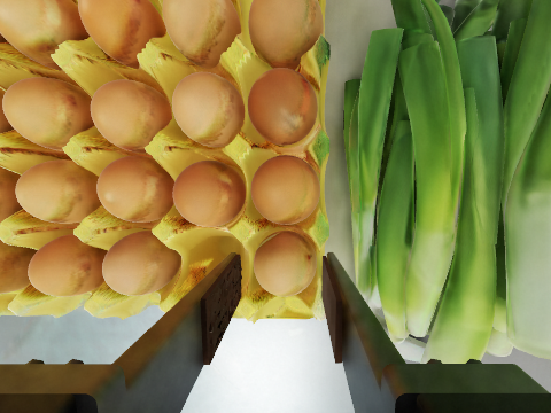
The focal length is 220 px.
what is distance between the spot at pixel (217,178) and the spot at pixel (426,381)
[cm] ~12.4 centimetres.
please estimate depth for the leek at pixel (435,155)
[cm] ~12.7 centimetres.
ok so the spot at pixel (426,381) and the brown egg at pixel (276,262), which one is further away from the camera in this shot The brown egg at pixel (276,262).
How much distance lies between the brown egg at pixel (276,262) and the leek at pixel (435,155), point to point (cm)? ~11.7 centimetres.
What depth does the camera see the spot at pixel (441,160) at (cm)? ~12.6 centimetres.
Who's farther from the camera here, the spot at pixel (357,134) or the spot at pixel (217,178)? The spot at pixel (357,134).
